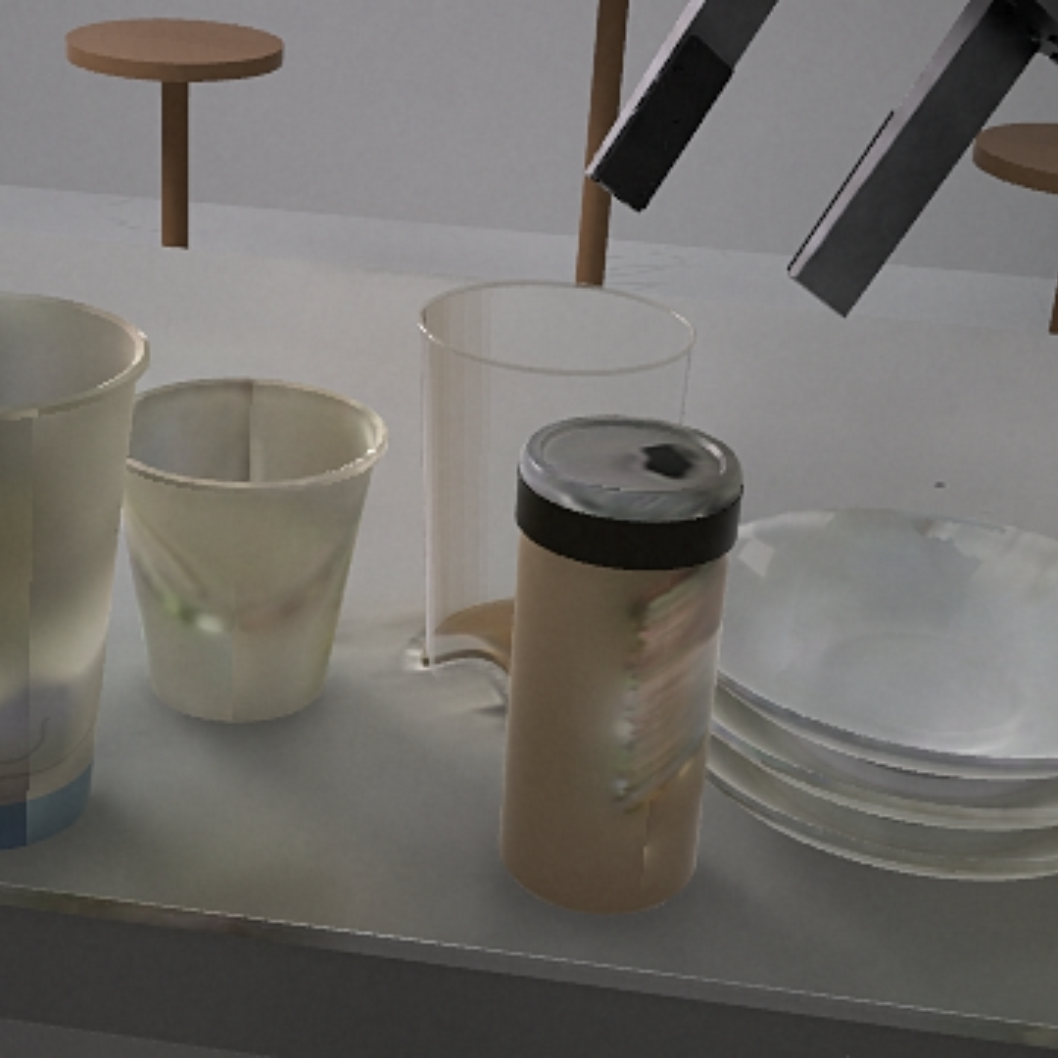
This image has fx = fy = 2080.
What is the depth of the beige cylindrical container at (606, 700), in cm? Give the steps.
Physical size ≈ 5.3 cm
Edge pixels: (508, 718), (708, 738)
Apparent size = √((708 − 508)² + (738 − 718)²) = 201 px
Distance = focal length × physical size / apparent size = 2080 × 5.3 / 201 = 54.8 cm
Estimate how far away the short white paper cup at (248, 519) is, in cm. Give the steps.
Physical size ≈ 11.1 cm
Edge pixels: (225, 719), (265, 379)
Apparent size = √((265 − 225)² + (719 − 379)²) = 342 px
Distance = focal length × physical size / apparent size = 2080 × 11.1 / 342 = 67.5 cm
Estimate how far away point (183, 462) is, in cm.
66.9
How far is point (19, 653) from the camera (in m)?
0.543
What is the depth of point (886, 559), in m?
0.666
